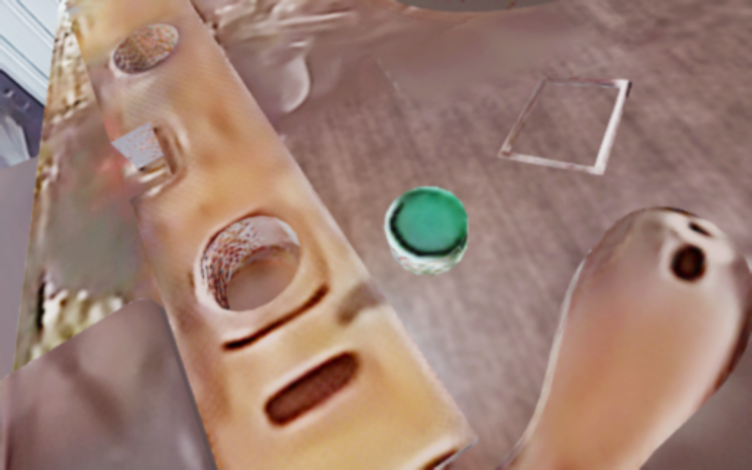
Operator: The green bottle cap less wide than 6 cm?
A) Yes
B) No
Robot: A
